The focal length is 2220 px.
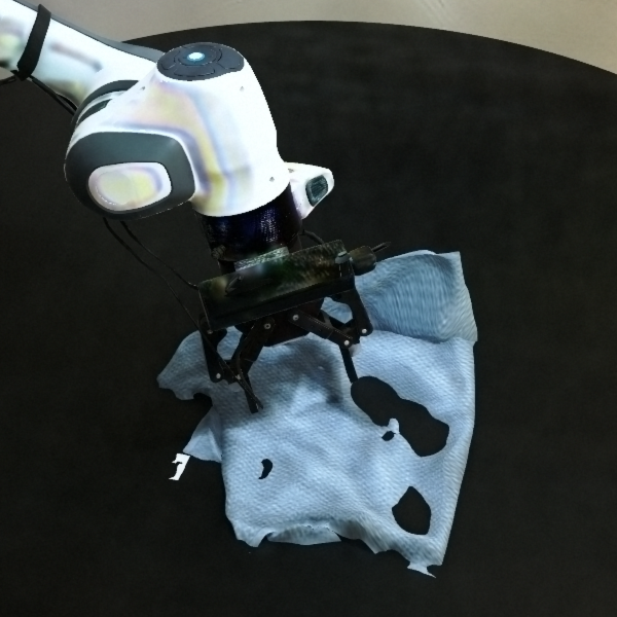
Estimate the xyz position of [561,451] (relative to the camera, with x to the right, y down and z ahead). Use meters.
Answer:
(0.229, 0.129, 2.001)

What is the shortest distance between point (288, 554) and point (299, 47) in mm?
836

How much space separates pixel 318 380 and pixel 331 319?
0.069m

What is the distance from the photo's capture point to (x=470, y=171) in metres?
2.357

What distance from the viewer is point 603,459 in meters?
1.994

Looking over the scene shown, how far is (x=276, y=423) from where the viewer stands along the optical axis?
199.8cm

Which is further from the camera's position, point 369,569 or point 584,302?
point 584,302

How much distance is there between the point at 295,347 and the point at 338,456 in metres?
0.143

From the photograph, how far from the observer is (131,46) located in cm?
194.9

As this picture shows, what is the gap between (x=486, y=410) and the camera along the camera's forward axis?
2046 mm

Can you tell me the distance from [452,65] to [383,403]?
0.606 m

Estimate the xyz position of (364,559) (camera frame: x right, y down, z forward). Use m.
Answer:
(0.048, 0.214, 1.889)

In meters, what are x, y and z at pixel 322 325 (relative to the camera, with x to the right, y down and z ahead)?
(0.012, 0.015, 1.958)

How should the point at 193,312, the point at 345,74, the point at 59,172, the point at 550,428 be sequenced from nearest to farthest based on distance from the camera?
1. the point at 550,428
2. the point at 193,312
3. the point at 59,172
4. the point at 345,74

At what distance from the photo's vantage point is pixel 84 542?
6.242 feet

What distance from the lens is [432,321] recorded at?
2099 mm

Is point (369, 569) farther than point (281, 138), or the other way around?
point (281, 138)

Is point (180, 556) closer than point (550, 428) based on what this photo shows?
Yes

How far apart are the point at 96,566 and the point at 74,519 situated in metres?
0.061

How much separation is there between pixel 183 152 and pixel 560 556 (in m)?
0.470

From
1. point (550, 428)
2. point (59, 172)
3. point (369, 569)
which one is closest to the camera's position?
point (369, 569)

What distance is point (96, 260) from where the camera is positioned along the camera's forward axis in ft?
7.298

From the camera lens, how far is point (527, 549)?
1901 millimetres
